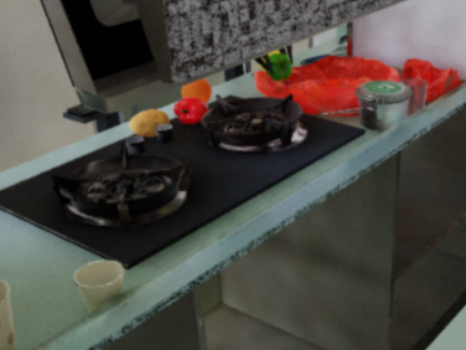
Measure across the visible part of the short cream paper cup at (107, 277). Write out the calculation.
True span: about 7.3 cm
Edge pixels: (80, 291), (125, 269)
Span in the image = sqrt((125 - 80)^2 + (291 - 269)^2) = 50 px
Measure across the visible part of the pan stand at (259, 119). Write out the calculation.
True span: about 23.9 cm
Edge pixels: (201, 119), (298, 119)
Span in the image = 298 - 201 = 97 px
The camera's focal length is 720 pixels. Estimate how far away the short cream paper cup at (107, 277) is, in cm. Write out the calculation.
Distance = focal length * true span / span in the image = 720 * 7.3 / 50 = 105.1 cm
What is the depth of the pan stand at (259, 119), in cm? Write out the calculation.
Distance = focal length * true span / span in the image = 720 * 23.9 / 97 = 177.4 cm
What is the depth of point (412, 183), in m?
2.381
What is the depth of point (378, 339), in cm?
200.4
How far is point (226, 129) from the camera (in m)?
1.737
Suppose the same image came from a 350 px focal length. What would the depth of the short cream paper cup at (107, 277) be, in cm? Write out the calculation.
Distance = focal length * true span / span in the image = 350 * 7.3 / 50 = 51.1 cm
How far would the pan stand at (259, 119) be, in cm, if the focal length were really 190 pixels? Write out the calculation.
Distance = focal length * true span / span in the image = 190 * 23.9 / 97 = 46.8 cm
